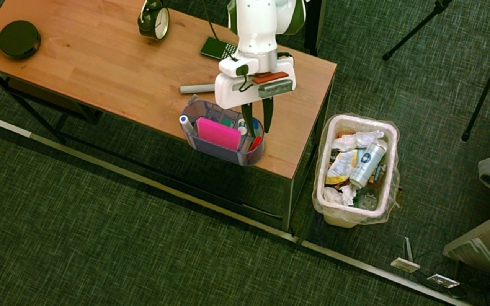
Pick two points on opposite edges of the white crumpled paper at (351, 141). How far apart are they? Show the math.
Physical size ≈ 17.1 cm
Edge pixels: (331, 145), (383, 135)
Size in pixels = √((383 - 331)² + (145 - 135)²) = 53 px
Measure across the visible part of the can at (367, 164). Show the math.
Physical size ≈ 15.2 cm
Edge pixels: (355, 184), (379, 145)
Size in pixels = √((379 - 355)² + (184 - 145)²) = 46 px
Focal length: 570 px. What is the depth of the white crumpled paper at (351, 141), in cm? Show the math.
Distance = focal length × physical size / size in pixels = 570 × 17.1 / 53 = 183.9 cm
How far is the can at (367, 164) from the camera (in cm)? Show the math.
Distance = focal length × physical size / size in pixels = 570 × 15.2 / 46 = 188.3 cm
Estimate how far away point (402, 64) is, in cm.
240.2
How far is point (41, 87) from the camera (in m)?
1.637
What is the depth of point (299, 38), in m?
2.468
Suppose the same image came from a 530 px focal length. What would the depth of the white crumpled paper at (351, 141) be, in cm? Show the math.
Distance = focal length × physical size / size in pixels = 530 × 17.1 / 53 = 171.0 cm
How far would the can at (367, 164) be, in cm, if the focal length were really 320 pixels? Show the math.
Distance = focal length × physical size / size in pixels = 320 × 15.2 / 46 = 105.7 cm
